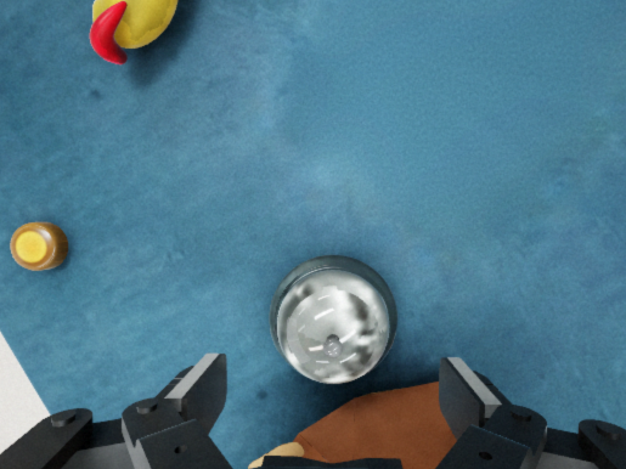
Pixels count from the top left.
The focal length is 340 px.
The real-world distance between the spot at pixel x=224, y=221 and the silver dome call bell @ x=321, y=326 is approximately 4 in.
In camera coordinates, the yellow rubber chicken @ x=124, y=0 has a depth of 7 in.
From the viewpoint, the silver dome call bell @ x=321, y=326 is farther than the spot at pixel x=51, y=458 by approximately 4 in.
